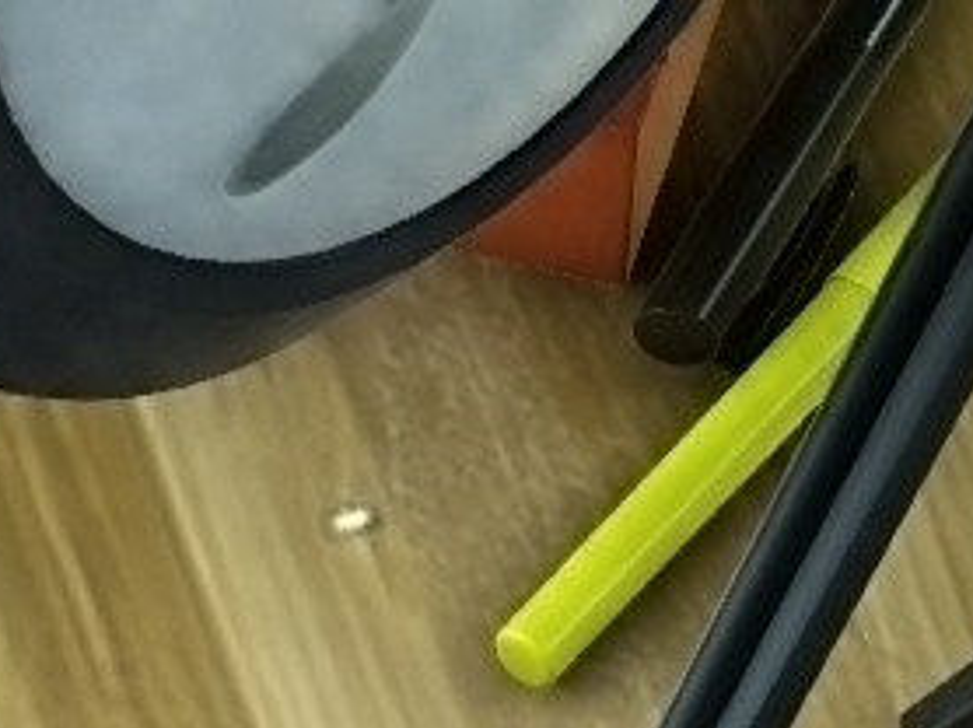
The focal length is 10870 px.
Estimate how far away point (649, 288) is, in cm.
146.2
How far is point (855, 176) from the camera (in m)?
1.470
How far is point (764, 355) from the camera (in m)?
1.444
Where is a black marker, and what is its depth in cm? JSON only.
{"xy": [736, 253], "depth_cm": 145.0}
